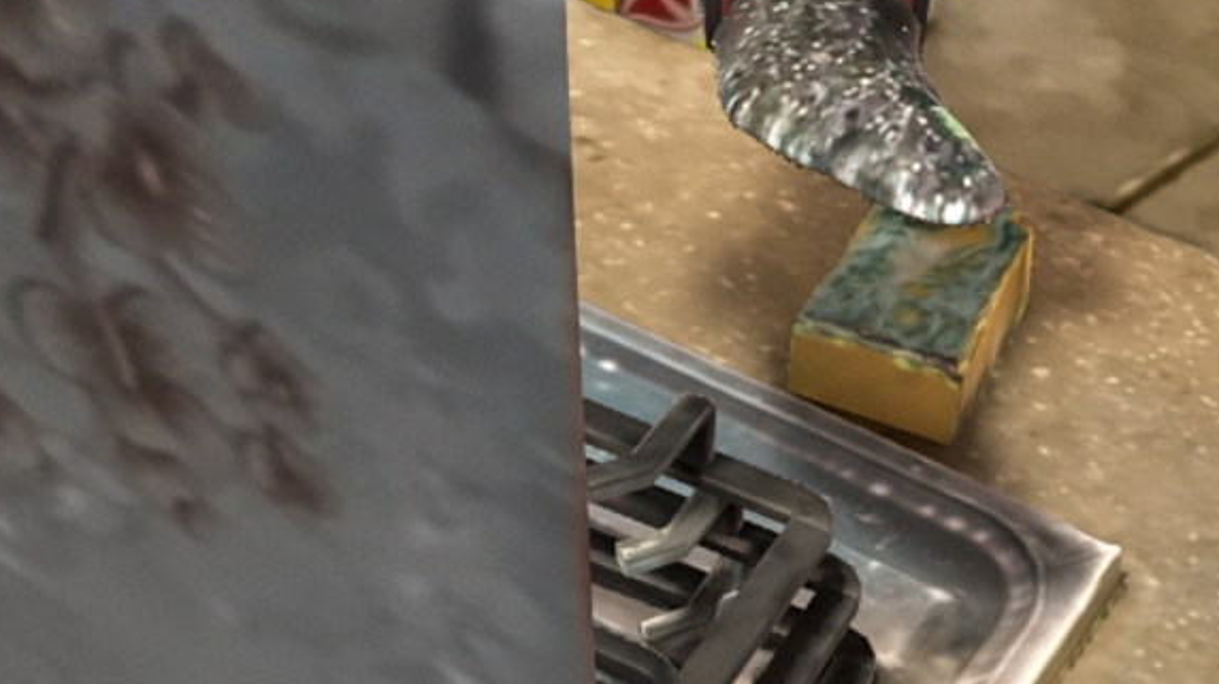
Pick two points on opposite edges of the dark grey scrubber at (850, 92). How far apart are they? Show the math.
Physical span ≈ 6.0 cm
Edges: (758, 140), (919, 57)
Span in pixels = sqrt((919 - 758)^2 + (140 - 57)^2) = 181 px
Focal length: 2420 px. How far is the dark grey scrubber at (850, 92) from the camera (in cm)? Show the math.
Depth = focal length * physical span / span in pixels = 2420 * 6.0 / 181 = 80.2 cm
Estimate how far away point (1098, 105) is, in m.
2.608
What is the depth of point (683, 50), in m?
1.190
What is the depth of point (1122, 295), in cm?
106.7
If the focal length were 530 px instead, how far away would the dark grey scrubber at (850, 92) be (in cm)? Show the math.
Depth = focal length * physical span / span in pixels = 530 * 6.0 / 181 = 17.6 cm
